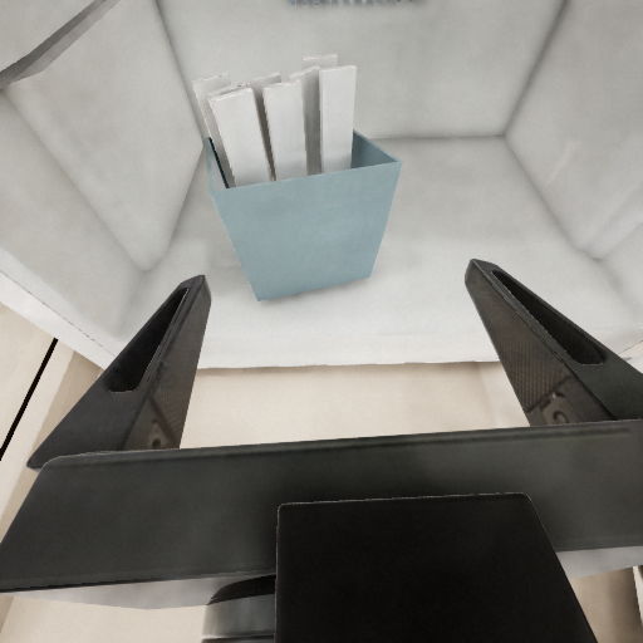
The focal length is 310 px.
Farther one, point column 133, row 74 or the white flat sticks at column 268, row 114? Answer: Probably point column 133, row 74.
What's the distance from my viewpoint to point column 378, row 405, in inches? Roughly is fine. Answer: Somewhere near 9 inches.
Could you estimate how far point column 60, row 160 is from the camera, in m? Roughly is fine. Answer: I'd say 0.14 metres.
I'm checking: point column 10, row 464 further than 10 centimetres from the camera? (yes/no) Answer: yes
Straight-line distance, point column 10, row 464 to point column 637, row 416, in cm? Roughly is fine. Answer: Best guess: 27 centimetres.
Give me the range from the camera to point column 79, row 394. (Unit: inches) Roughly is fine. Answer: I'd estimate 8 inches.
